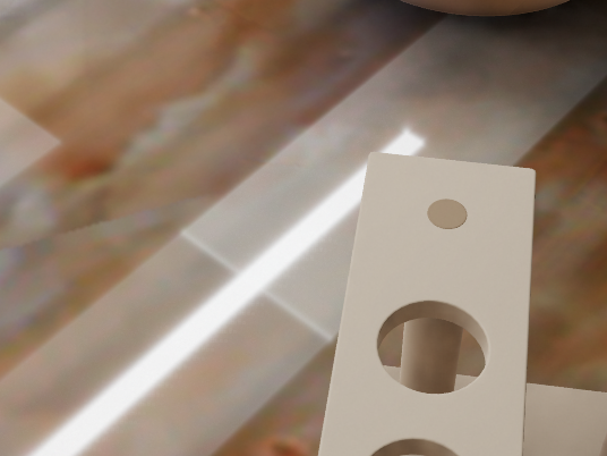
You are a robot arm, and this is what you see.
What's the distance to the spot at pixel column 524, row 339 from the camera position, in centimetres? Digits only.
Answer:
21.4
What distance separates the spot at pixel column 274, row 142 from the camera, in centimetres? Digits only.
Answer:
36.3
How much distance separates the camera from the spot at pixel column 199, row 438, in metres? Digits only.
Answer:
0.299
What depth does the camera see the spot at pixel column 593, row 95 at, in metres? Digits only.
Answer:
0.374
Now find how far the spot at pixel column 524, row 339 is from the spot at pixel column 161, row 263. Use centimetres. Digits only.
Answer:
14.4
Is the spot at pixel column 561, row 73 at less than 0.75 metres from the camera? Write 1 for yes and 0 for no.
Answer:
1
